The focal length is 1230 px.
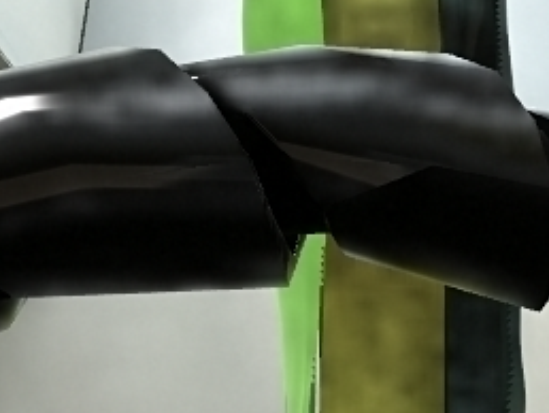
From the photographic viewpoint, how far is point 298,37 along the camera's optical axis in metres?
0.129

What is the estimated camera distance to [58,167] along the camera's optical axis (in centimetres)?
5.6

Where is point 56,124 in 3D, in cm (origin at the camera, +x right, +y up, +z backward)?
(-1.0, 0.4, -5.6)

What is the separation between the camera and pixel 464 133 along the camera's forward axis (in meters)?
0.061

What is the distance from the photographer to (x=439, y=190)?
0.198ft

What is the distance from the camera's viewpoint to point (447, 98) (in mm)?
61

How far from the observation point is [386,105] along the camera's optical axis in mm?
60

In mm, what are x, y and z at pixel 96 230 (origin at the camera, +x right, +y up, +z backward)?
(-8, -1, -57)

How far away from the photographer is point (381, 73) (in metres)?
0.061

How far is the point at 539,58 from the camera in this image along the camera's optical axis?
346mm

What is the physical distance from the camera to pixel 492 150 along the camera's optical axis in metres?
0.061
